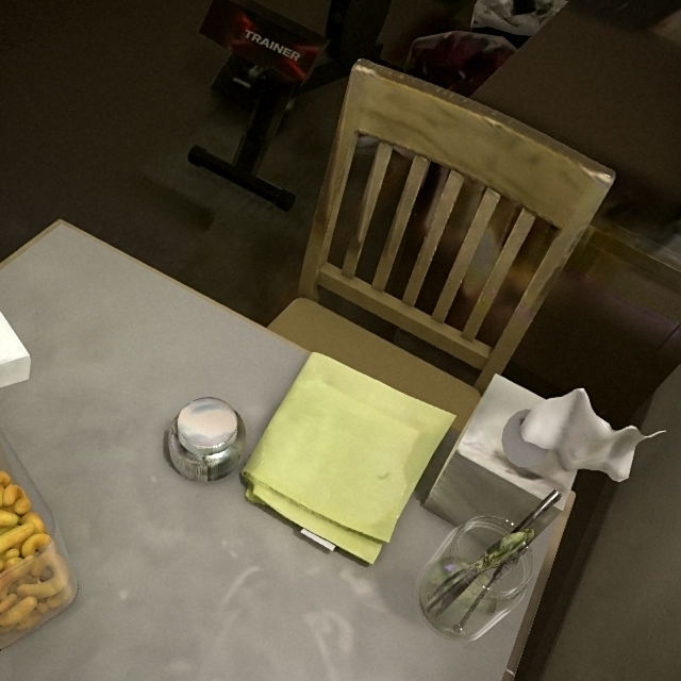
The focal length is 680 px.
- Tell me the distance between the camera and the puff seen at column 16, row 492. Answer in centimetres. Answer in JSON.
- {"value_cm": 63.7}
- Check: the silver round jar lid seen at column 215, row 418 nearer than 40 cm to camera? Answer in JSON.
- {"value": false}
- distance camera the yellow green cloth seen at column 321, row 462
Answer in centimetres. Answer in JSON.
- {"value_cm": 73.0}
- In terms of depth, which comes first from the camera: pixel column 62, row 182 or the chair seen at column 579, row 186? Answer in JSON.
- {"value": "chair seen at column 579, row 186"}
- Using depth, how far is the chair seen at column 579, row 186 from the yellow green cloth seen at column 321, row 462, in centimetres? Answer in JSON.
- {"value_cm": 55.1}
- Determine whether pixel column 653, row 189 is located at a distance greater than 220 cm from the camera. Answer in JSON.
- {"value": false}
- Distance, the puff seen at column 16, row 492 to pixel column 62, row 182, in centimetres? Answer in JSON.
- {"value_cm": 162.9}
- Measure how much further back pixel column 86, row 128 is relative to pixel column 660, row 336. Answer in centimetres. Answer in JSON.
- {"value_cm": 92.2}
